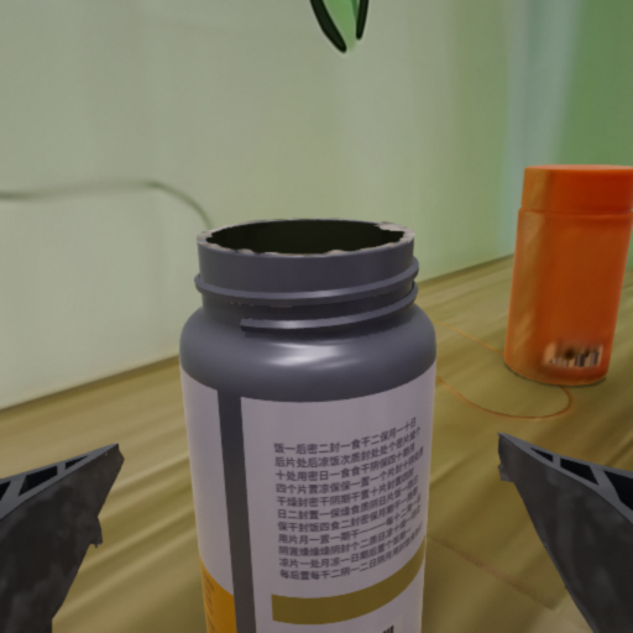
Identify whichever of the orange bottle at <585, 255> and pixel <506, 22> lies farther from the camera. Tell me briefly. Probably pixel <506, 22>.
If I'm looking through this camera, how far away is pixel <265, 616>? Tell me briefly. Looks like 103 millimeters.
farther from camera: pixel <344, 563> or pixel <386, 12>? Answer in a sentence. Pixel <386, 12> is more distant.
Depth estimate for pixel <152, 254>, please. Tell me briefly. 297 millimeters.
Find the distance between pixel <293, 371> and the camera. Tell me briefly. Approximately 86 millimeters.
